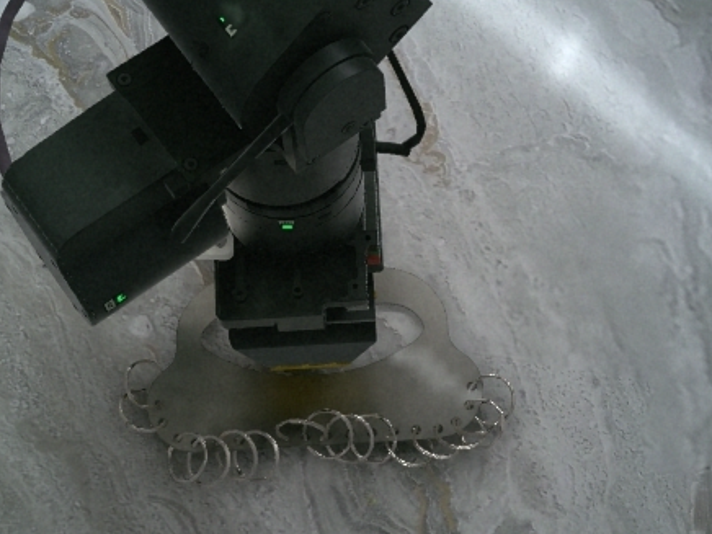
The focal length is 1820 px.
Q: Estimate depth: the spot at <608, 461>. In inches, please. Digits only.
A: 30.8
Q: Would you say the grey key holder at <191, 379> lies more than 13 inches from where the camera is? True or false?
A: true
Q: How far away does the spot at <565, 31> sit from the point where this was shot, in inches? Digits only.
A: 33.9
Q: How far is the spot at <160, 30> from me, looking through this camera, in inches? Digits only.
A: 34.1
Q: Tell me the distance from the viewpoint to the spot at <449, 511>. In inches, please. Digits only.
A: 30.6
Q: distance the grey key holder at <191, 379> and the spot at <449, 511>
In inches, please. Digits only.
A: 5.0
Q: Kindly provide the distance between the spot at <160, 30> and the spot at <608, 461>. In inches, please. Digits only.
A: 11.6
